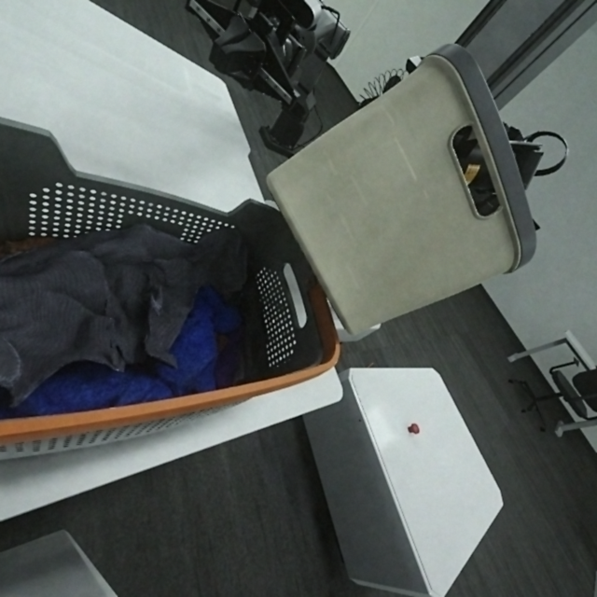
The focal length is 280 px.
Input: I'm wondering how far the beige box near [385, 255] is from the grey plastic basket near [38, 171]. In cm, please.
Output: 36.1 cm.
Input: Does the surface at [339, 430] appear closer to the camera than the grey plastic basket near [38, 171] in this picture? (yes/no)
Output: No.
Input: Guess how far the dark grey towel near [64, 308] is from the lens. In cm, please.
Output: 27.9 cm.
Input: Tell me how far it is between the surface at [339, 430] and the dark grey towel near [64, 308]. In cm, please.
Output: 100.7 cm.
Input: When you look at this photo, can you tell me which of the two, the surface at [286, 464] or the beige box near [385, 255], is positioned farther away from the camera that took it?
Output: The surface at [286, 464].
Input: Give the 3D distance separating the surface at [259, 44] and the surface at [308, 486]. In cm, please.
Output: 144.4 cm.
Input: Depth reading at the surface at [342, 44] in cm?
Output: 61.4 cm.
Input: how far away is the surface at [259, 44] from the camera in this shot
In cm, please.
Output: 33.2 cm.
